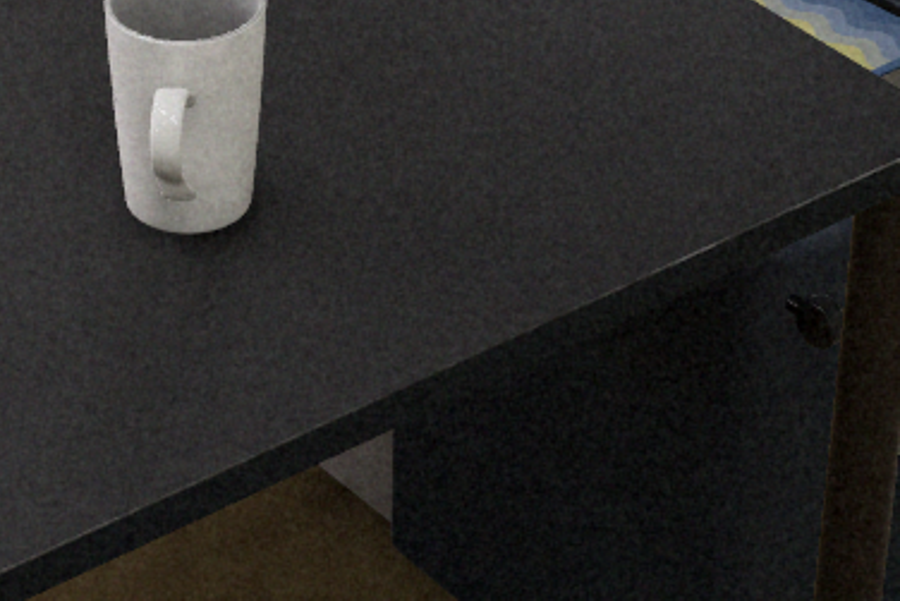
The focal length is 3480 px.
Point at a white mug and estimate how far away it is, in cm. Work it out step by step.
Position in the image: (190, 82)
Opposite edges: (113, 96), (260, 96)
Span in the image = 260 − 113 = 147 px
Actual span ≈ 7.8 cm
Depth = focal length × actual span / span in the image = 3480 × 7.8 / 147 = 184.7 cm
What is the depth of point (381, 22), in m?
2.037
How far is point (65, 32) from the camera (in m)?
2.043
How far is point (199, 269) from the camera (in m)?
1.836
